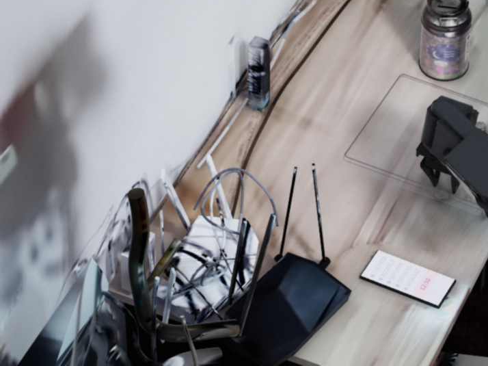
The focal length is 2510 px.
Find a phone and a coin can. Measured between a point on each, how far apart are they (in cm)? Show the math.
Phone: pixel (381, 265), depth ≈ 436.1 cm
Coin can: pixel (452, 44), depth ≈ 465.3 cm
Difference across the image ≈ 41.2 cm
Depth difference = 465.3 - 436.1 = 29.2 cm
Total distance = √(difference across the image² + depth difference²) = √(41.2² + 29.2²) = 50.5 cm
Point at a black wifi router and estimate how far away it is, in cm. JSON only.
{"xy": [280, 315], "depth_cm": 422.2}
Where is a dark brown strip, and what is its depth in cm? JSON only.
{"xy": [344, 7], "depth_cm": 482.3}
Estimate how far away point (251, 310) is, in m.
4.215
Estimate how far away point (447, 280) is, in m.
4.343
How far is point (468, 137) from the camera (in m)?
4.178
